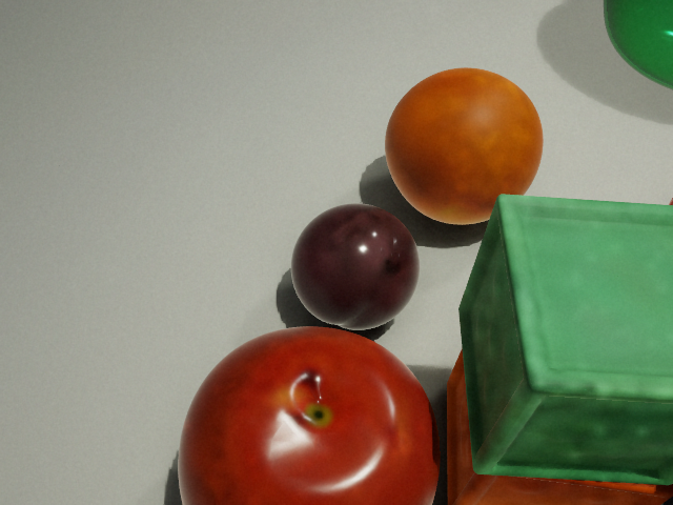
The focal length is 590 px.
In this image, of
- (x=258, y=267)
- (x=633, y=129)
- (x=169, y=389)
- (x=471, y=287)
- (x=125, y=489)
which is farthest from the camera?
(x=633, y=129)

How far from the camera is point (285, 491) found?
0.453ft

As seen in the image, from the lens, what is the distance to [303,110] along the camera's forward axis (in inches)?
13.48

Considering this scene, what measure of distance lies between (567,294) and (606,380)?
0.023m

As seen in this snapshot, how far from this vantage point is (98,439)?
21.5cm

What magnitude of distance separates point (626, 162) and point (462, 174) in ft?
0.453

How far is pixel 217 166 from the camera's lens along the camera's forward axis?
31.0 cm

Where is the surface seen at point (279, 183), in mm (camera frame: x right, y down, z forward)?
(-30, -36, 303)

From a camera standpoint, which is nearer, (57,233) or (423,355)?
(423,355)

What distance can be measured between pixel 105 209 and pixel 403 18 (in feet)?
0.820

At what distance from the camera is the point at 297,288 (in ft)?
0.751

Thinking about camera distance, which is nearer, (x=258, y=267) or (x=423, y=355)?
(x=423, y=355)

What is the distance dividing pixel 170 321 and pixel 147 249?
0.140 ft

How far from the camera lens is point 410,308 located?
0.257 metres

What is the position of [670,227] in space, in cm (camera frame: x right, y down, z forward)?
(8.5, -0.6, 14.8)

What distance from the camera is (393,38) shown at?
396 mm

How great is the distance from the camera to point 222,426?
14.7 cm
